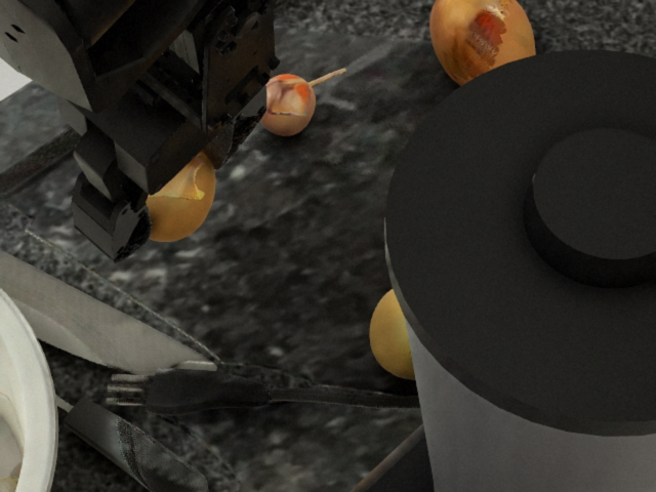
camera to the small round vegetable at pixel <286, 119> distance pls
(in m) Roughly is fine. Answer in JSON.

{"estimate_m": 0.99}

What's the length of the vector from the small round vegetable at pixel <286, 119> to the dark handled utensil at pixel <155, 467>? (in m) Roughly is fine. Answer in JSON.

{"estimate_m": 0.22}

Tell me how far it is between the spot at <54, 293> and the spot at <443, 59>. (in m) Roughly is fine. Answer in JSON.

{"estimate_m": 0.26}

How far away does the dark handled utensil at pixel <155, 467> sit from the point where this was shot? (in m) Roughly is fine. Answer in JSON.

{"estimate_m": 0.88}

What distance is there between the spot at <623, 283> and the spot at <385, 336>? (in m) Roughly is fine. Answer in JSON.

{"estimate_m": 0.37}

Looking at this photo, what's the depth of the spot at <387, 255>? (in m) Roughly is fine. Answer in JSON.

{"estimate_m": 0.54}

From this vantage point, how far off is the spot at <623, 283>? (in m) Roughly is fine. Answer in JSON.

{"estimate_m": 0.53}

